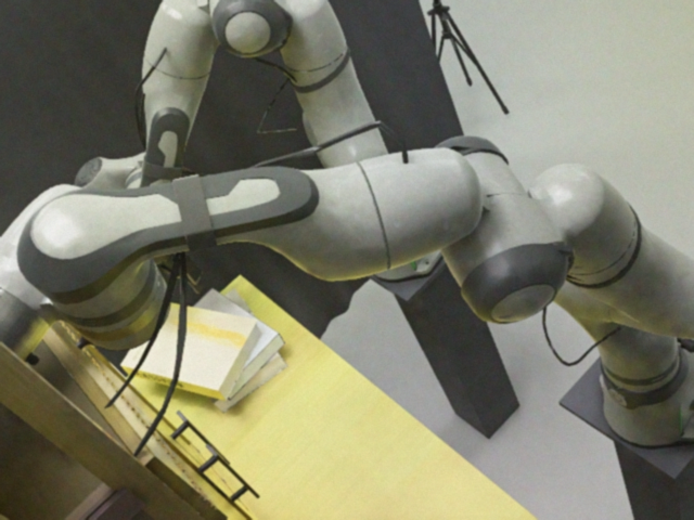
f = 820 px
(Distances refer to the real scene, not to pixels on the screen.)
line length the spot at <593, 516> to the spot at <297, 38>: 139 centimetres
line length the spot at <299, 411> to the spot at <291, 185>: 95 centimetres
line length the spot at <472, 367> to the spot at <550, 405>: 35 centimetres
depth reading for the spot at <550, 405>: 225 centimetres
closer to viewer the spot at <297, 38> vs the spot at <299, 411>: the spot at <297, 38>
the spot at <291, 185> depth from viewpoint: 73 centimetres
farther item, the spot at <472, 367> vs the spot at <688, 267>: the spot at <472, 367>
